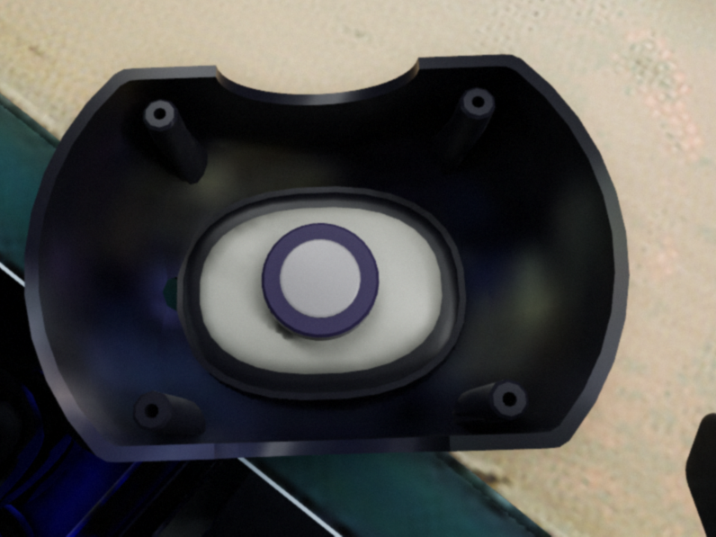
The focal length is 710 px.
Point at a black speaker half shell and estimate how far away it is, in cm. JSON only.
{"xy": [418, 235], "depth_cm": 13.1}
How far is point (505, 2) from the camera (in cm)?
15.2
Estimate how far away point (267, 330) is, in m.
0.124
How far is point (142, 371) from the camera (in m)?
0.117
